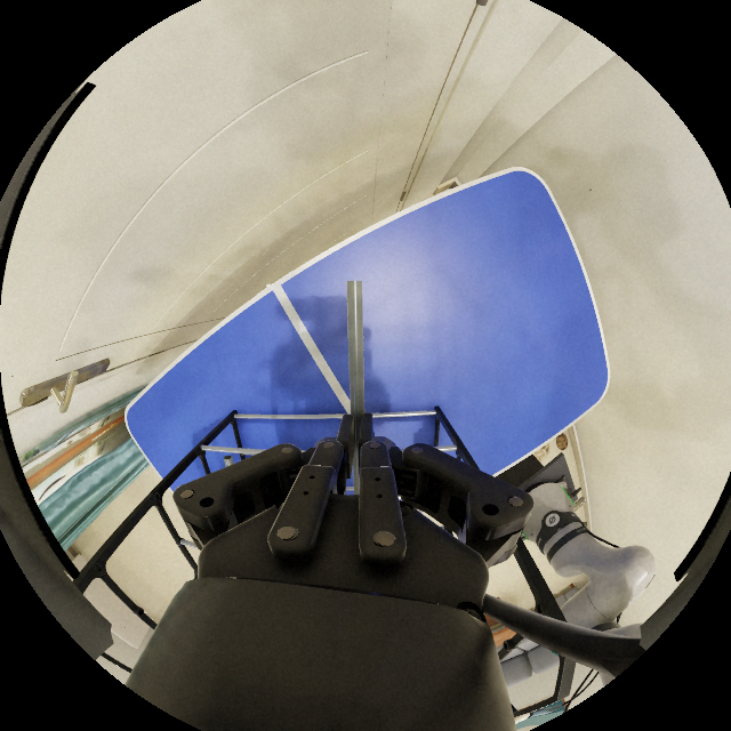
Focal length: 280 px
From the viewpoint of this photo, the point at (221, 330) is 0.483 m away.
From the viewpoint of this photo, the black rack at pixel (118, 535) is 0.168 m away.
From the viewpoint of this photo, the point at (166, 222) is 0.265 m away.
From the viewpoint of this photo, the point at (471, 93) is 0.317 m away.
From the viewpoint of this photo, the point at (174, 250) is 0.338 m away.
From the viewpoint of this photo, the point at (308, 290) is 0.466 m away.
